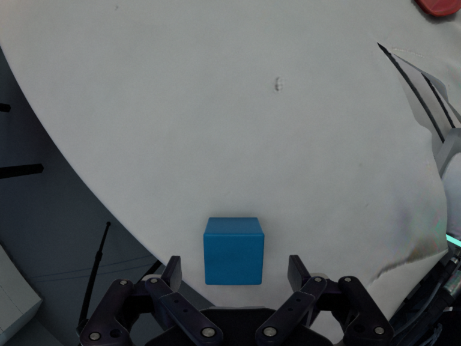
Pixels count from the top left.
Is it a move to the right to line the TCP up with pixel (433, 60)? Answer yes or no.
Yes.

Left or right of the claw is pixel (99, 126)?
Left.

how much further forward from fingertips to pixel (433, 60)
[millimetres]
48 mm.

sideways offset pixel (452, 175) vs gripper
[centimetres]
Right: 28.4 cm.

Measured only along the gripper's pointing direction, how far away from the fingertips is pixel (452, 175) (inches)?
0.5 in.

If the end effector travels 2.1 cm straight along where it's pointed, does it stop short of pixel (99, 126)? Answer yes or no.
Yes.

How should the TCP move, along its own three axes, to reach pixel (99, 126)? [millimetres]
Left: 148 mm, then up: 121 mm, then forward: 48 mm.

